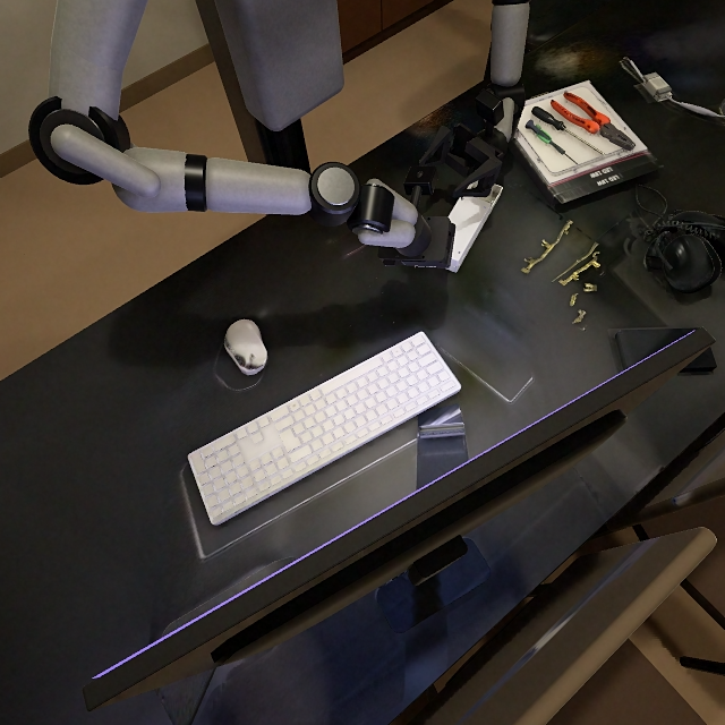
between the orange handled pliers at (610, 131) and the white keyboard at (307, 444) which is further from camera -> orange handled pliers
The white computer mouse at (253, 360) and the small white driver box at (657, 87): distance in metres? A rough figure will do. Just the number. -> 1.00
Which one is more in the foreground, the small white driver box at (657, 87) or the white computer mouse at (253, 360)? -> white computer mouse
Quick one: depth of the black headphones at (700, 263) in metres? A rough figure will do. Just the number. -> 0.85
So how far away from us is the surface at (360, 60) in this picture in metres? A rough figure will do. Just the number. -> 2.36
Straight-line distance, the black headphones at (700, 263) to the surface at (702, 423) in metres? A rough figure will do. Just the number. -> 0.26
